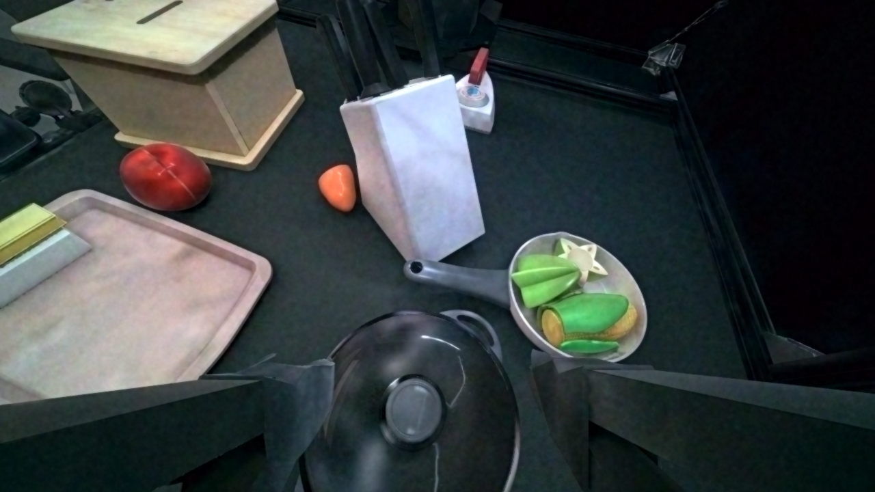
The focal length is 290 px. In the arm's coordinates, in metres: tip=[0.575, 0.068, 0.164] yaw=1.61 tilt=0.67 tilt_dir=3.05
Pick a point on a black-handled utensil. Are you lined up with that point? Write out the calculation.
Black-handled utensil: at (369, 77)
Going straight down, the gripper lands at: (419, 393)
Gap right in the image ≈ -0.040 m
Gap up in the image ≈ 0.178 m
Image right, in the arm's axes = (cos(yaw), sin(yaw)) = (cos(1.61), sin(1.61)) = (-0.039, 0.999)
Image up, in the arm's axes = (-sin(yaw), cos(yaw)) = (-0.999, -0.039)
Move = gap right × image right + gap up × image up = -0.040 × (-0.039, 0.999) + 0.178 × (-0.999, -0.039) = (-0.176, -0.047) m
Goal = tip + move = (0.575, 0.068) + (-0.176, -0.047) = (0.399, 0.021) m
Length of the move = √((-0.176)² + (-0.047)²) = 0.182 m
Lined up (within 0.02 m)? 0.182 ≥ 0.02, so no
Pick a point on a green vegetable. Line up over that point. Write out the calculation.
Green vegetable: at (590, 317)
Going straight down, the gripper lands at: (419, 393)
Gap right in the image ≈ 0.128 m
Gap up in the image ≈ 0.055 m
Image right, in the arm's axes = (cos(yaw), sin(yaw)) = (cos(1.61), sin(1.61)) = (-0.039, 0.999)
Image up, in the arm's axes = (-sin(yaw), cos(yaw)) = (-0.999, -0.039)
Move = gap right × image right + gap up × image up = 0.128 × (-0.039, 0.999) + 0.055 × (-0.999, -0.039) = (-0.060, 0.126) m
Goal = tip + move = (0.575, 0.068) + (-0.060, 0.126) = (0.515, 0.194) m
Length of the move = √((-0.060)² + 0.126²) = 0.140 m
Lined up before moving (within 0.02 m)? 0.140 ≥ 0.02, so no
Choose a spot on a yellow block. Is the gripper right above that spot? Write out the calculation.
Yellow block: at (13, 240)
Going straight down, the gripper lands at: (419, 393)
Gap right in the image ≈ -0.298 m
Gap up in the image ≈ 0.104 m
Image right, in the arm's axes = (cos(yaw), sin(yaw)) = (cos(1.61), sin(1.61)) = (-0.039, 0.999)
Image up, in the arm's axes = (-sin(yaw), cos(yaw)) = (-0.999, -0.039)
Move = gap right × image right + gap up × image up = -0.298 × (-0.039, 0.999) + 0.104 × (-0.999, -0.039) = (-0.092, -0.302) m
Goal = tip + move = (0.575, 0.068) + (-0.092, -0.302) = (0.483, -0.234) m
Length of the move = √((-0.092)² + (-0.302)²) = 0.316 m
Lined up (within 0.02 m)? 0.316 ≥ 0.02, so no
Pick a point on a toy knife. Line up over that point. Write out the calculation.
Toy knife: at (326, 28)
Going straight down, the gripper lands at: (419, 393)
Gap right in the image ≈ -0.073 m
Gap up in the image ≈ 0.216 m
Image right, in the arm's axes = (cos(yaw), sin(yaw)) = (cos(1.61), sin(1.61)) = (-0.039, 0.999)
Image up, in the arm's axes = (-sin(yaw), cos(yaw)) = (-0.999, -0.039)
Move = gap right × image right + gap up × image up = -0.073 × (-0.039, 0.999) + 0.216 × (-0.999, -0.039) = (-0.213, -0.081) m
Goal = tip + move = (0.575, 0.068) + (-0.213, -0.081) = (0.362, -0.013) m
Length of the move = √((-0.213)² + (-0.081)²) = 0.228 m
Lined up before moving (within 0.02 m)? 0.228 ≥ 0.02, so no
